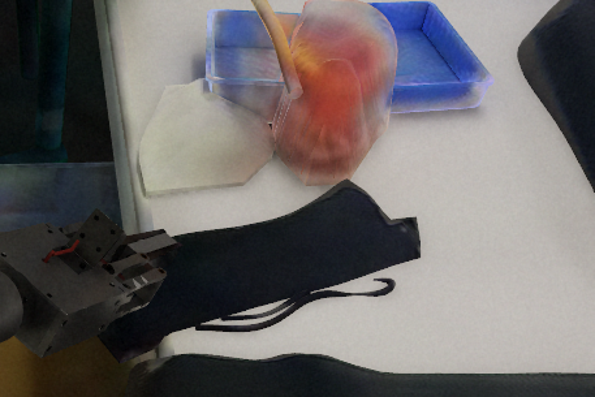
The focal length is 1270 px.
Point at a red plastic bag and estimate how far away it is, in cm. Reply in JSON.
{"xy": [328, 137], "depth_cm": 123.8}
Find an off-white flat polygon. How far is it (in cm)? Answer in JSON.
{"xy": [182, 154], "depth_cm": 124.2}
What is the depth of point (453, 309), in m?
1.11
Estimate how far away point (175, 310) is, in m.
1.06
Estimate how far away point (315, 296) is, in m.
1.10
